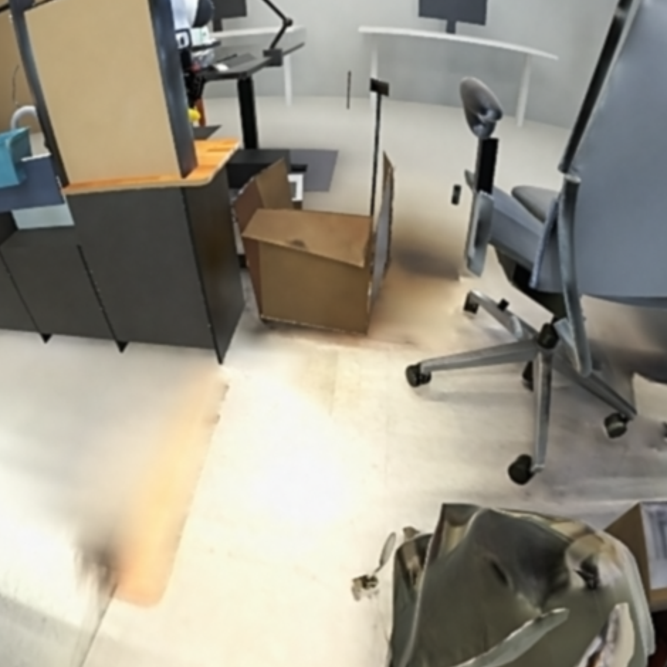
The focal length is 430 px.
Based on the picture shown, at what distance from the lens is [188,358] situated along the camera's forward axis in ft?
4.041

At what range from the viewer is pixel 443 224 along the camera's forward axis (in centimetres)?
187.1

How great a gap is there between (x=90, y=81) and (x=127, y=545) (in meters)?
1.026

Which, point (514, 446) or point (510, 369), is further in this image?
point (510, 369)

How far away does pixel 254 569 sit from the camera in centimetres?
79.6

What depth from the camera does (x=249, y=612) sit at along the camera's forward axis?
2.383ft

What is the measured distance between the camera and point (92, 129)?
30.38 inches

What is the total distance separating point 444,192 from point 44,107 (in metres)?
1.899

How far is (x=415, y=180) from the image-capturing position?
223.0 cm

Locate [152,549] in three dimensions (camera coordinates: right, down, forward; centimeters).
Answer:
(-39.4, 48.1, 80.4)

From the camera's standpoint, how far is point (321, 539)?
0.856 meters

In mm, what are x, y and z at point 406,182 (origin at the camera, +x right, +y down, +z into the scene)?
(404, -817, 2209)

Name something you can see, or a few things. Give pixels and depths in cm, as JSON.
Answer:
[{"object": "open carton", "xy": [324, 293], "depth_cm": 127.2}]

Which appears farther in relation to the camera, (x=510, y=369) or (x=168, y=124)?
(x=510, y=369)

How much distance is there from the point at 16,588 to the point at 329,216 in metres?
1.251

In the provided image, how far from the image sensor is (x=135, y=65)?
674 mm

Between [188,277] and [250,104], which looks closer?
[188,277]

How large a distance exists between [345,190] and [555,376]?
1.375m
